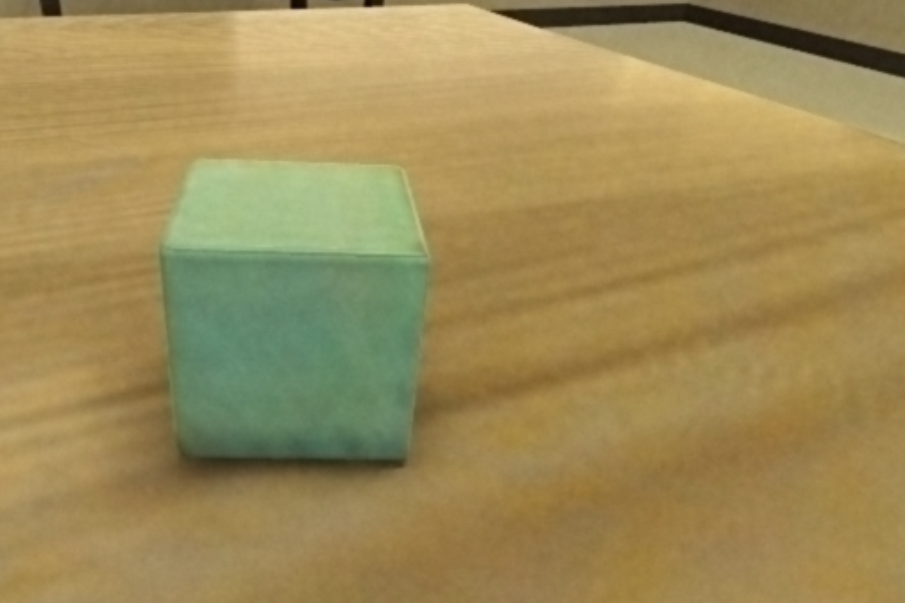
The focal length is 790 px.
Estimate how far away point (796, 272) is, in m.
0.159
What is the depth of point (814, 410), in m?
0.118
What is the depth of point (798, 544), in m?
0.095
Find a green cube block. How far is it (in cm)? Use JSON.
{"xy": [317, 258], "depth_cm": 8.6}
